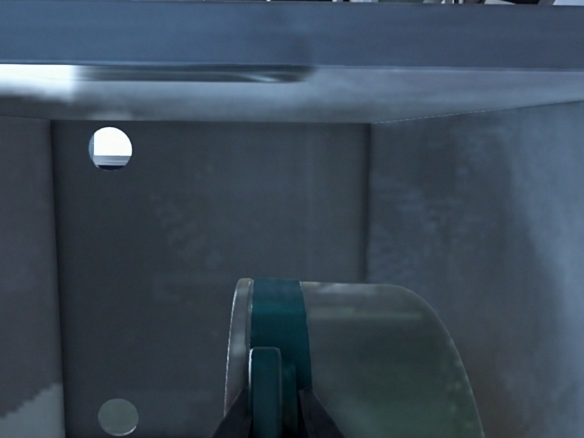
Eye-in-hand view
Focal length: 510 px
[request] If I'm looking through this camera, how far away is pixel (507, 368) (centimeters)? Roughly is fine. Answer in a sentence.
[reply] Seen from the camera, pixel (507, 368) lies at a depth of 16 centimeters.
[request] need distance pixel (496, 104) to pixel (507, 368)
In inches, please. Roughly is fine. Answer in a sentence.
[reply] Between pixel (496, 104) and pixel (507, 368), the distance is 3 inches.
